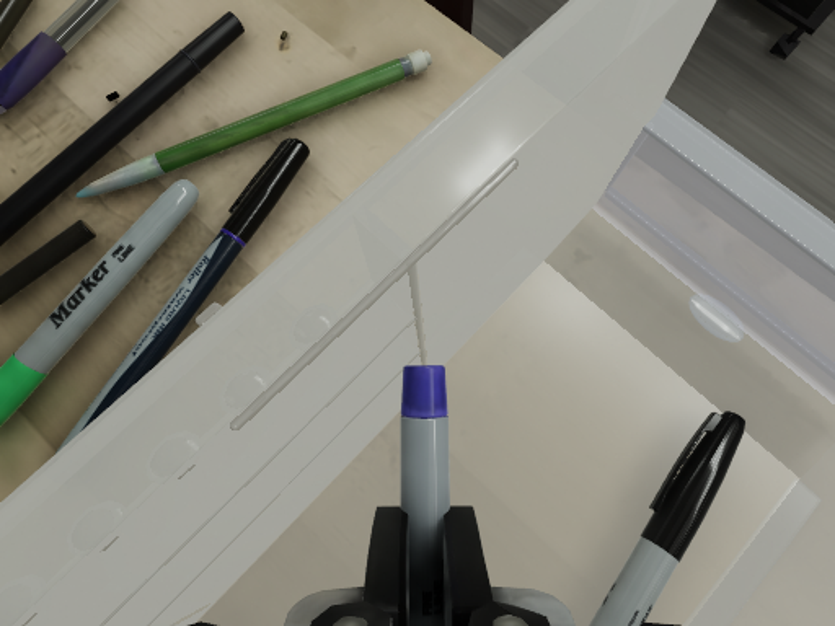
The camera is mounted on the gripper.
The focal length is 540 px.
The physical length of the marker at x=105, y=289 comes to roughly 8.5 cm.
